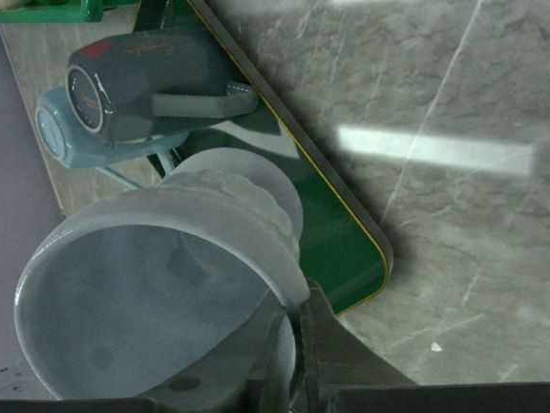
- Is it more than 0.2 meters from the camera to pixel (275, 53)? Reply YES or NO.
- YES
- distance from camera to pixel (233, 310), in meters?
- 0.194 meters from the camera.
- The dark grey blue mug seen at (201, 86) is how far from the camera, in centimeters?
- I'd say 32.7 centimeters.
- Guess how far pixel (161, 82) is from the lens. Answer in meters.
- Close to 0.304 meters.
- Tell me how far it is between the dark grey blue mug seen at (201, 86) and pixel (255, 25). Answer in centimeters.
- roughly 6.4 centimeters
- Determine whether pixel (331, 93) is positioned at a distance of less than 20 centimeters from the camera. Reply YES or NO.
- NO
